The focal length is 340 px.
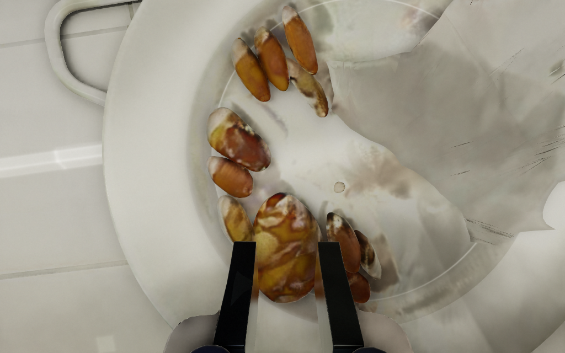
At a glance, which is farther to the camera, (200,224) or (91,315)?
(91,315)

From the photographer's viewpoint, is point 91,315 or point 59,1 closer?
point 59,1

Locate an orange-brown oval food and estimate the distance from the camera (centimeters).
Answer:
(226, 180), 14.3 centimeters

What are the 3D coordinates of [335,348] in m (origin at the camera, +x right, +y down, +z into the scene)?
(0.012, 0.039, 0.076)

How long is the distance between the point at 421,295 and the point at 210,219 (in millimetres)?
99

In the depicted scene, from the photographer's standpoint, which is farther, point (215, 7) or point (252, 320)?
point (215, 7)

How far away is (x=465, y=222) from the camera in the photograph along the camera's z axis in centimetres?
15.0

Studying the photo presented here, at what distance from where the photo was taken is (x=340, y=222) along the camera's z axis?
0.473 ft

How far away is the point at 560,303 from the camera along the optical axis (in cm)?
13.7

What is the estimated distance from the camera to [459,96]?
128mm

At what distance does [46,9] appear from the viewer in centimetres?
15.4

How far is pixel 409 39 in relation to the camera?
0.145 m

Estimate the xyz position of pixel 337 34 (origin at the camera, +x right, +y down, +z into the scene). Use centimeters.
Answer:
(2.4, -6.1, 14.4)

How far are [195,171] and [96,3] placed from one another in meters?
0.088

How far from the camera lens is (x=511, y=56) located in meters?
0.120

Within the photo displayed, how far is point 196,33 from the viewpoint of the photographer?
0.133m

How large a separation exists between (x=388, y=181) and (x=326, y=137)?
0.034m

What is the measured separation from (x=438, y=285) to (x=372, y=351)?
0.095 metres
